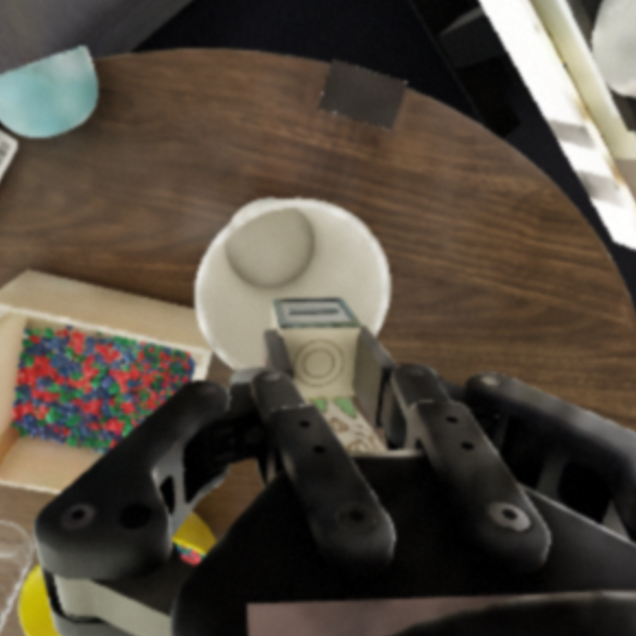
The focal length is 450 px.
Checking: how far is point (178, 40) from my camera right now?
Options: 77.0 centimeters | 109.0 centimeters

109.0 centimeters

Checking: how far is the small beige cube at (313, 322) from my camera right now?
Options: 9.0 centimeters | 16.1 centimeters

16.1 centimeters

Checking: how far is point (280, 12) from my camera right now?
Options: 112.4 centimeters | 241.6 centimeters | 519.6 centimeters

112.4 centimeters

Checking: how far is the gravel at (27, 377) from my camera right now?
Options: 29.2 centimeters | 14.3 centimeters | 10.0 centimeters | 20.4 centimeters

29.2 centimeters

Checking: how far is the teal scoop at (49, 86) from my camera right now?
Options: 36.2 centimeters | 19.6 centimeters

19.6 centimeters

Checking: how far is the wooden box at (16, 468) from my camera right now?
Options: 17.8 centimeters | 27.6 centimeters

27.6 centimeters

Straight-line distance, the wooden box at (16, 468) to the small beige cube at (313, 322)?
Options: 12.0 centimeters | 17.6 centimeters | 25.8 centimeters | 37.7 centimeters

25.8 centimeters

